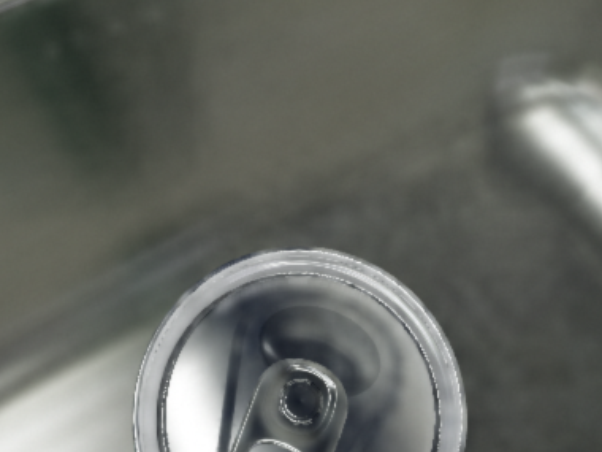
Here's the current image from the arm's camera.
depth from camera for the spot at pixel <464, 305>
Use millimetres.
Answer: 228
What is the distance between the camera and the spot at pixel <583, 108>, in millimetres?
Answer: 241
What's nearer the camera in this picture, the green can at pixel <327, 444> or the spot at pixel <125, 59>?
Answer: green can at pixel <327, 444>
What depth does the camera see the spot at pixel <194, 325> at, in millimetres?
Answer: 122
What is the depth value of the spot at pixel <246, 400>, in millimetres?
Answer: 113
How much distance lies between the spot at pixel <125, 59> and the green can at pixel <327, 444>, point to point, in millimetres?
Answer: 93
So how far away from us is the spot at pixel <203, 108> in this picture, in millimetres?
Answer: 176
